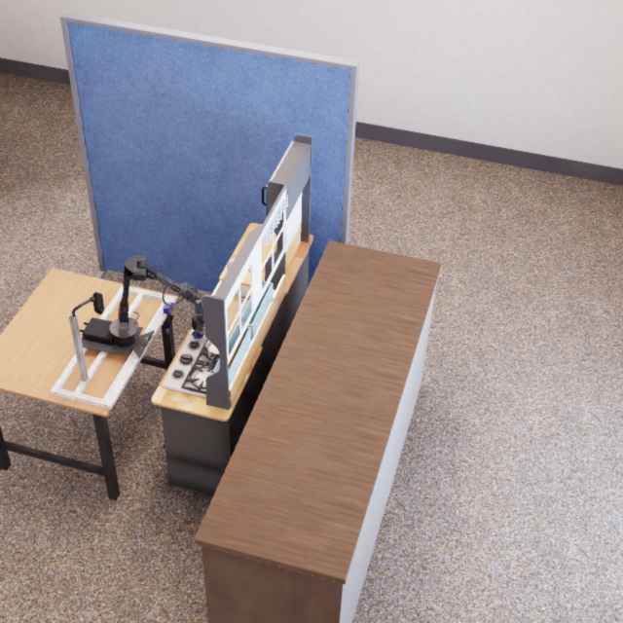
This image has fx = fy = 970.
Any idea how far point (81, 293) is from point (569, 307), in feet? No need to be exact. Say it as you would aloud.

eight feet

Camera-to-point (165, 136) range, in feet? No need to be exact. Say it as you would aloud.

thirteen feet

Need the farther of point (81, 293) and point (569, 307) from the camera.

point (569, 307)

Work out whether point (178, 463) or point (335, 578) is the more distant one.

point (178, 463)

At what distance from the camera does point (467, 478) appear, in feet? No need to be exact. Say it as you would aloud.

thirteen feet

